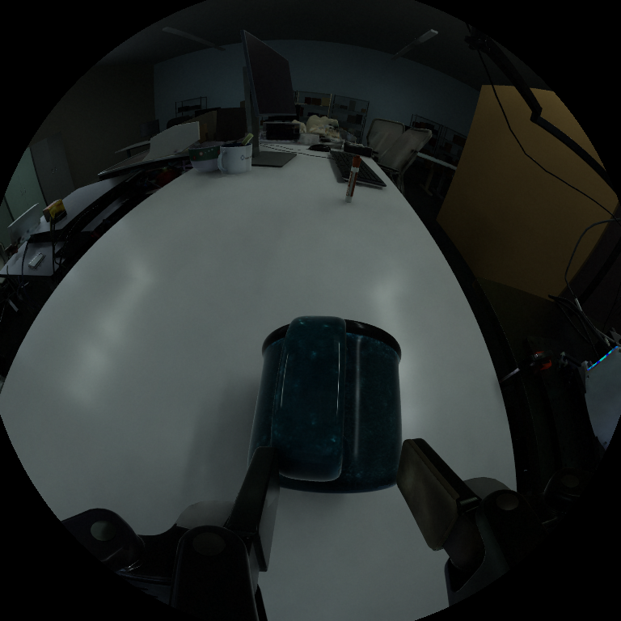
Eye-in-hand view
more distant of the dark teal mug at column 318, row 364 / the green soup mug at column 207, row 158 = green soup mug
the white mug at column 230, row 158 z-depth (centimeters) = 54.5
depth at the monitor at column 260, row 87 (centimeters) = 40.8
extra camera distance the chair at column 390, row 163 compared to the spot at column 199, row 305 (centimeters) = 111.8
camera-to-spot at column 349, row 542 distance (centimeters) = 11.1
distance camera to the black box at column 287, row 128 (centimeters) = 102.5
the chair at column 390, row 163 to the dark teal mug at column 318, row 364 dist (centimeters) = 181.2
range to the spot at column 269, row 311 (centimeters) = 25.7
